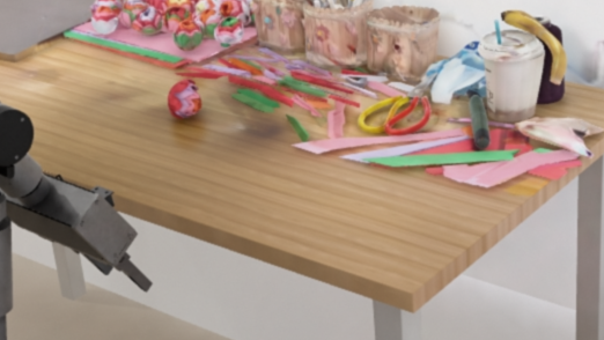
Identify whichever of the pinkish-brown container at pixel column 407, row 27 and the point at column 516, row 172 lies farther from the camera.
My answer is the pinkish-brown container at pixel column 407, row 27.
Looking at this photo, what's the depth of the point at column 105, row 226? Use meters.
Maybe 1.26 m.
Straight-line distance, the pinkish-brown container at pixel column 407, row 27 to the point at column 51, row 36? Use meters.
Best guess: 0.66 m.
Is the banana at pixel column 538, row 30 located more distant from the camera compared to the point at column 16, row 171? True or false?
true
